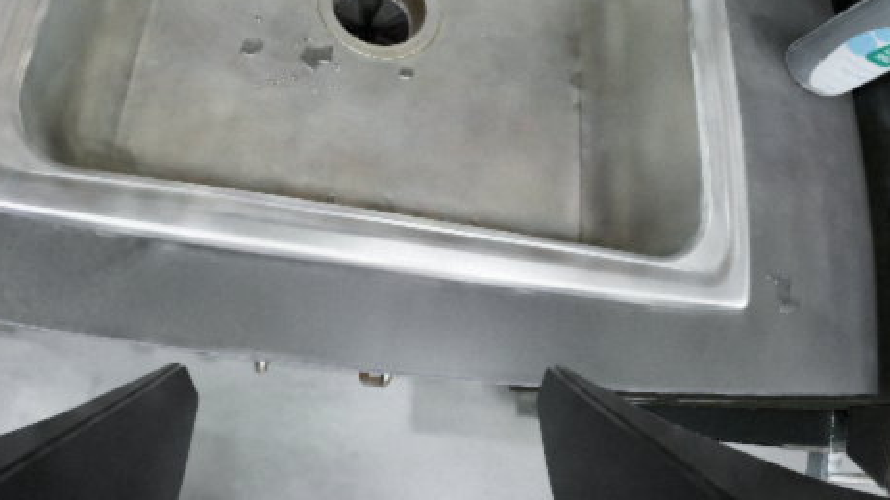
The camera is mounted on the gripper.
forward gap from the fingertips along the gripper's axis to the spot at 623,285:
19.9 centimeters.
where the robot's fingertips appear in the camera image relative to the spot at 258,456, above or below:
Above.
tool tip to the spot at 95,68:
44.1 centimeters.
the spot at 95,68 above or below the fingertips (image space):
Above.
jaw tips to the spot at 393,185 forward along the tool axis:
33.7 centimeters.
